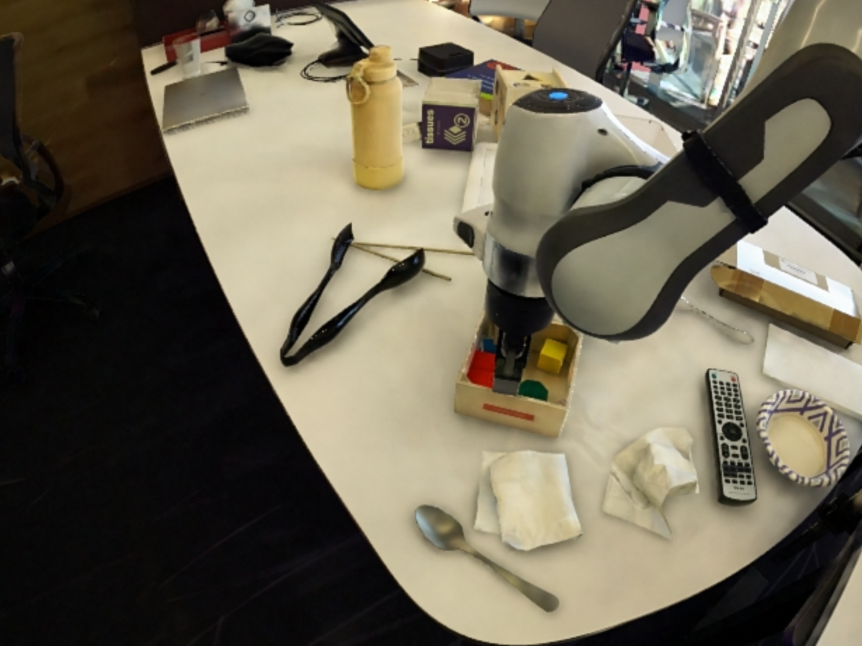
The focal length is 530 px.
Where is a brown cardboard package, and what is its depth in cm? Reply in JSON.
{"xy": [743, 269], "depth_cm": 80.3}
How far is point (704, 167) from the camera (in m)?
0.268
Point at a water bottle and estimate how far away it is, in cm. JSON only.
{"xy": [379, 152], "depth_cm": 87.9}
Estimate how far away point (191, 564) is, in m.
1.100
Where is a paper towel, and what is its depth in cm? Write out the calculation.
Position in the image: (508, 499)
Endpoints: (477, 500), (571, 500)
Size in the image = 571 − 477 = 94 px
True size ≈ 10.2 cm
Depth = focal length × true size / size in the image = 530 × 10.2 / 94 = 57.5 cm
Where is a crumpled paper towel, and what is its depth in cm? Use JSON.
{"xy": [637, 499], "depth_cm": 58.6}
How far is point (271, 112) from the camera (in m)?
1.134
